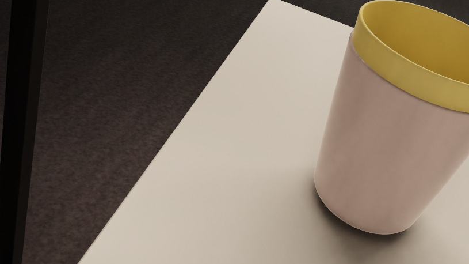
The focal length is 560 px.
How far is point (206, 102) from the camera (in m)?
0.322
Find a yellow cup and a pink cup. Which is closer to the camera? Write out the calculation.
Yellow cup: pixel (422, 44), depth ~ 28.4 cm
Pink cup: pixel (371, 177), depth ~ 24.6 cm
Depths: 24.6 < 28.4
Answer: pink cup
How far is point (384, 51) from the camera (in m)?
0.222
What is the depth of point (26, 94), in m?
0.552
